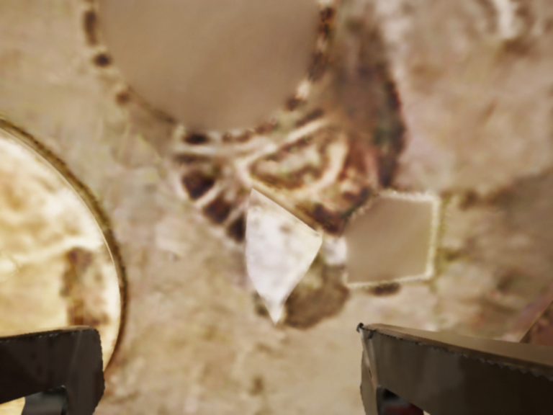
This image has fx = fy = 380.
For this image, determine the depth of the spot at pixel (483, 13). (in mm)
roughly 121 mm
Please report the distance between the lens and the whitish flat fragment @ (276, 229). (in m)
roughly 0.148 m
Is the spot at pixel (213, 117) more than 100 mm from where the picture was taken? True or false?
true
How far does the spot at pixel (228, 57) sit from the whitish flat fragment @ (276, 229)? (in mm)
roughly 66 mm
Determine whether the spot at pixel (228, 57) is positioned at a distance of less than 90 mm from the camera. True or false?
false
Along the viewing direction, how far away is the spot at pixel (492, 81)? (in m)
roughly 0.127 m
